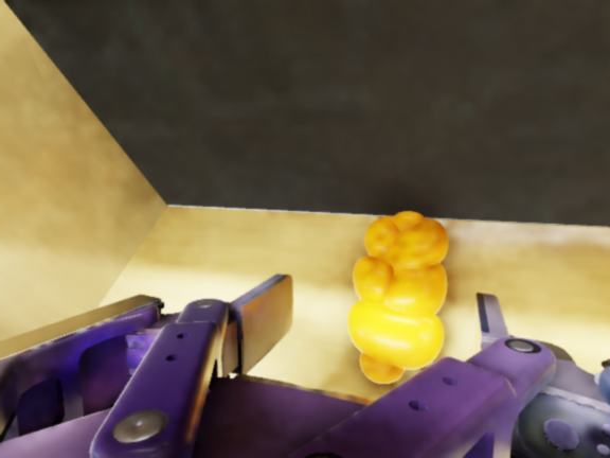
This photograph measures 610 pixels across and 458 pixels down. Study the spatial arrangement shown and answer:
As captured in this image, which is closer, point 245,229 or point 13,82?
point 13,82

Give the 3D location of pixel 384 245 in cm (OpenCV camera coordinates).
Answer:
(3.6, 0.7, 17.3)

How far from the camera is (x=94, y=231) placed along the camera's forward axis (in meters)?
0.227

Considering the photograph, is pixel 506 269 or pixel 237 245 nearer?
pixel 506 269

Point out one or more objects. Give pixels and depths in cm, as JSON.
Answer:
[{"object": "lumpy orange toy", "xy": [404, 322], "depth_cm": 14.8}]

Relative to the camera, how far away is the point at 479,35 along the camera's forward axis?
126mm

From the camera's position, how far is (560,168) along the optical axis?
154 mm

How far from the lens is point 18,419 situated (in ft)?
0.271

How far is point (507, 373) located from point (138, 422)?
6.0 cm

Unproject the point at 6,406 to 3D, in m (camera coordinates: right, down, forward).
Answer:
(-0.053, 0.032, 0.071)

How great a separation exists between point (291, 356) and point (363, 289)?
4.6 centimetres

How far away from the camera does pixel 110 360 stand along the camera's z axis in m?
0.100

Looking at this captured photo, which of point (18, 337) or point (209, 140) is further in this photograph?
point (209, 140)

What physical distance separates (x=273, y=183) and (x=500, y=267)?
0.401 feet

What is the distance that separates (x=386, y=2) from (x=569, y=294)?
5.18 inches

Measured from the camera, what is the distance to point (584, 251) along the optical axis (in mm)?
166

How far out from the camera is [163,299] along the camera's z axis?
0.220 m

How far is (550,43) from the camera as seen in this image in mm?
122
